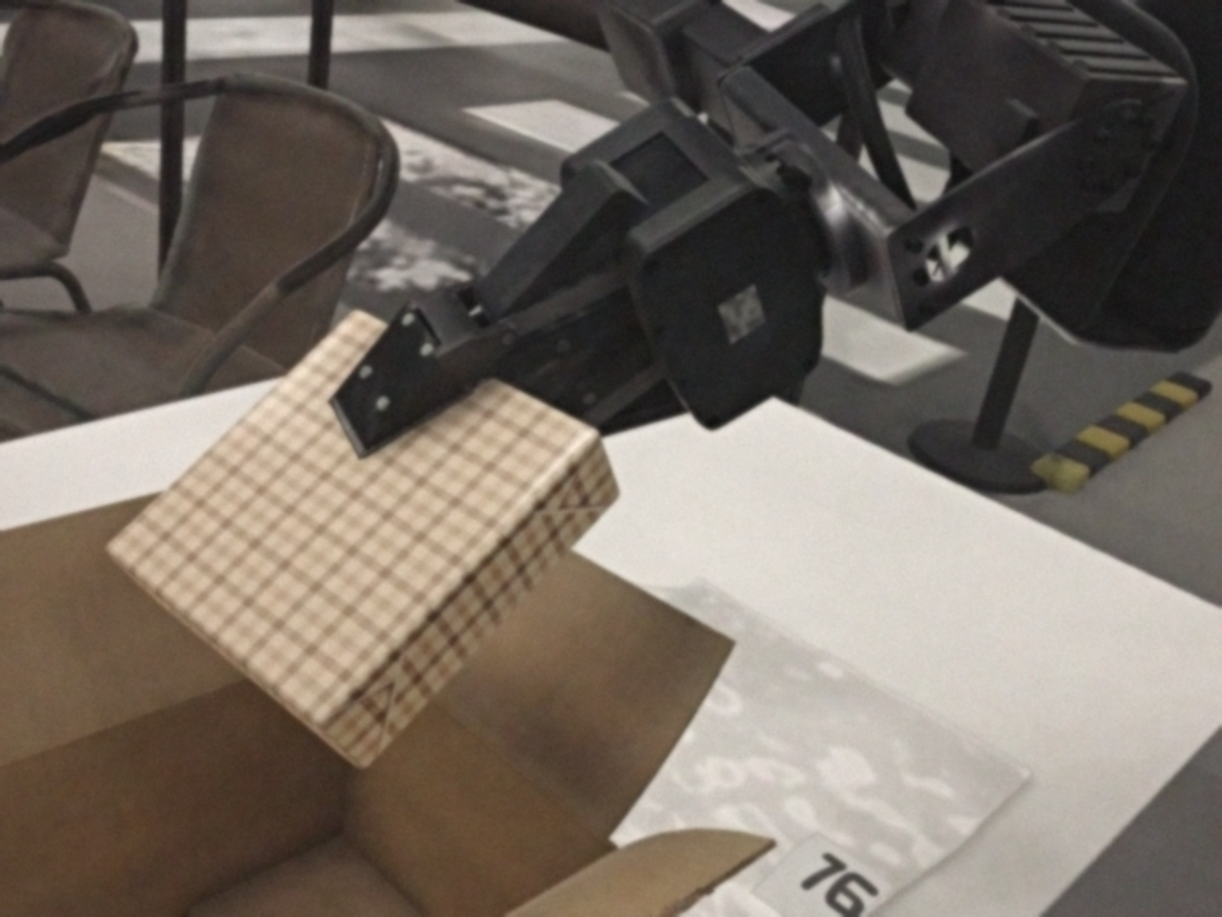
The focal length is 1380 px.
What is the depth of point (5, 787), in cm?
43.4
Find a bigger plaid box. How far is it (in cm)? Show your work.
Location: (261, 580)
Endpoints: (230, 663), (495, 378)
Span in pixels = sqrt((495 - 230)^2 + (663 - 378)^2) = 389 px
Actual span: about 10.4 cm
Distance from the camera = focal length * actual span / span in pixels = 1380 * 10.4 / 389 = 36.9 cm
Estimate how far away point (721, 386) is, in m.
0.409
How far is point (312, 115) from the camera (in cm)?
191.3
